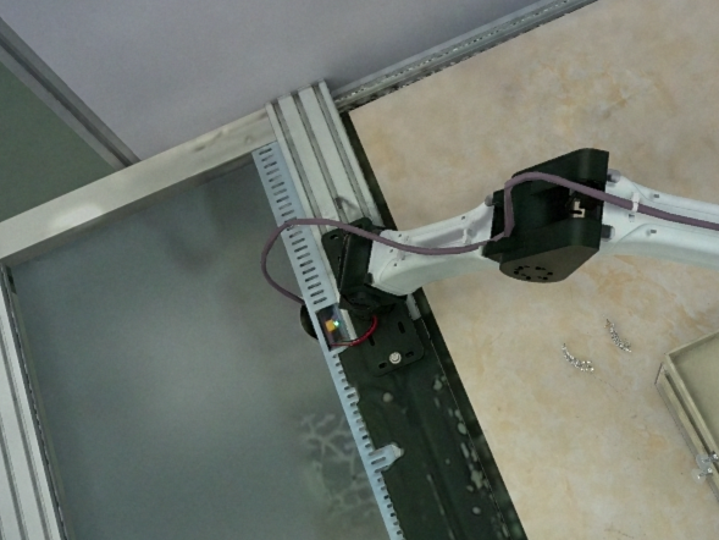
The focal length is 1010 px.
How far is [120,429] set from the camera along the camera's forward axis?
1.318 metres

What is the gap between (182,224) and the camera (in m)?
1.395

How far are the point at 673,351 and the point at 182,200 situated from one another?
2.317 ft

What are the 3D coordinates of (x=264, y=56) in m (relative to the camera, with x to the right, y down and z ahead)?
(-0.122, -0.272, 1.289)

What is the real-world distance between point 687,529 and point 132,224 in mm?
824

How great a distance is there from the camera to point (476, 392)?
1.192 m

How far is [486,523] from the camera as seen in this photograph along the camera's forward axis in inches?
45.02

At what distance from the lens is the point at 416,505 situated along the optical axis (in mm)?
1166

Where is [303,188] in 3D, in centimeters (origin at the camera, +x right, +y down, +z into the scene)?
(-7.4, -10.7, 132.8)

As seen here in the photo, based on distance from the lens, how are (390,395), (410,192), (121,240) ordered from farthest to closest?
1. (121,240)
2. (410,192)
3. (390,395)

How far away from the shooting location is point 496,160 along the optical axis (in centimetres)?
128.1

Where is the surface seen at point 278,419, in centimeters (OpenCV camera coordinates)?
(-10.2, 19.0, 127.7)

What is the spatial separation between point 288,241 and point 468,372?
0.295m

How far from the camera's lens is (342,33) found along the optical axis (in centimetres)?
130.2

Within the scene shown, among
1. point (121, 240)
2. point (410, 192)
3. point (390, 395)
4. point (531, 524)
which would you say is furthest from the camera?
point (121, 240)

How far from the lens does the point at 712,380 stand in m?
1.036

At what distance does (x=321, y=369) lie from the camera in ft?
4.220

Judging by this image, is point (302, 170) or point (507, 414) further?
point (302, 170)

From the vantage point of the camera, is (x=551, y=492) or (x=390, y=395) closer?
(x=551, y=492)

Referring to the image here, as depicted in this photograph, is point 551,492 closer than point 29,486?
Yes

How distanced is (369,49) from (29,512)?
742 millimetres

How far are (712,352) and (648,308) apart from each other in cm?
14.5

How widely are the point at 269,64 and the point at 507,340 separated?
0.469 meters
